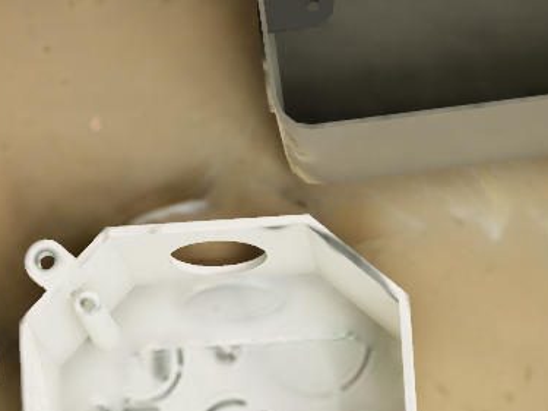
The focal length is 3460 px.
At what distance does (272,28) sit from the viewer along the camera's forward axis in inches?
31.66

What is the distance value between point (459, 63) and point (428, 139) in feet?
0.124

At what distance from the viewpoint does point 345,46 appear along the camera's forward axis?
0.845 metres

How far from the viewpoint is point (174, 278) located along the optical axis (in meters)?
0.828

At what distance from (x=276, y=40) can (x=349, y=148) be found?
5.0cm

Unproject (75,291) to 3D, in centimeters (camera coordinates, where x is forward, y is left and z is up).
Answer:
(80.3, 4.6, -2.0)

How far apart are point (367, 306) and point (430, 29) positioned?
2.91 inches

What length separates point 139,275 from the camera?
82.5 cm

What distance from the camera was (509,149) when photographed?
822 mm

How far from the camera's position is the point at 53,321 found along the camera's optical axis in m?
0.805

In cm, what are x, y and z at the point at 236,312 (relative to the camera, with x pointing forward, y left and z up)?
(82.6, 0.9, -2.5)

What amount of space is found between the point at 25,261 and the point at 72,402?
42mm

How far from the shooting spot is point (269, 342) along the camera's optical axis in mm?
823

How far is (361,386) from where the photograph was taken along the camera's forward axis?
0.817 m
